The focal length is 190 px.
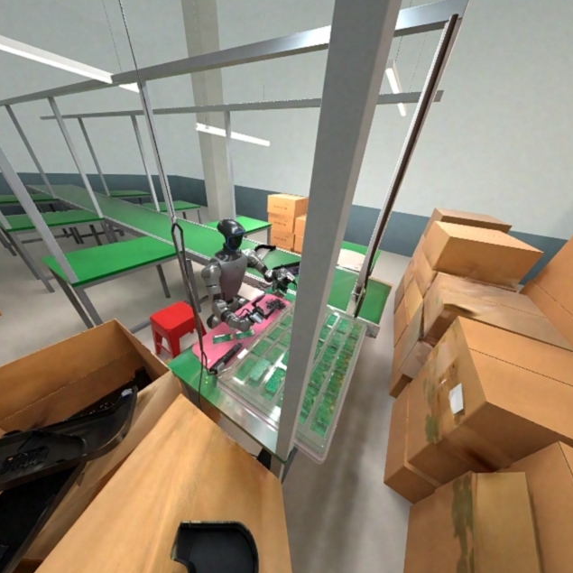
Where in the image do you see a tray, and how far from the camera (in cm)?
[271,346], 86.6 cm

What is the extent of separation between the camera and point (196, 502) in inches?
20.40

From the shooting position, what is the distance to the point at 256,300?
0.89 meters

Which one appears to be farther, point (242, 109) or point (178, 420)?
point (242, 109)

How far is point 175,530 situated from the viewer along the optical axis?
477mm

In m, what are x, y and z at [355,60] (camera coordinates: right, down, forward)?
(0.053, -0.169, 0.143)

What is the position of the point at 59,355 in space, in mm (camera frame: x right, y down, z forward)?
(-1065, 329, 904)

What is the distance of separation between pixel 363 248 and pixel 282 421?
221.3 centimetres

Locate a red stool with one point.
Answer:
[161,321]

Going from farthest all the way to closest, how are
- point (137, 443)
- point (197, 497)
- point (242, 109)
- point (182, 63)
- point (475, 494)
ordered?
point (242, 109)
point (182, 63)
point (137, 443)
point (475, 494)
point (197, 497)

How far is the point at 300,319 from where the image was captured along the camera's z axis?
0.947 feet

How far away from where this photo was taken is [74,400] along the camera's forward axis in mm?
1019

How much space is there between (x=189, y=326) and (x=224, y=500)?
4.004ft

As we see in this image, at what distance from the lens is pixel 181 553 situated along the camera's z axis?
413mm

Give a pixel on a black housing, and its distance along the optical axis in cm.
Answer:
(56,450), 55.2 cm

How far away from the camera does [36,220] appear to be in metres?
1.05

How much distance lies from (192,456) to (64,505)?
0.46 meters

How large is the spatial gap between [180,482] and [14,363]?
886 millimetres

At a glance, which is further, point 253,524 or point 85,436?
point 85,436

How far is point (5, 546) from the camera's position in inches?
16.86
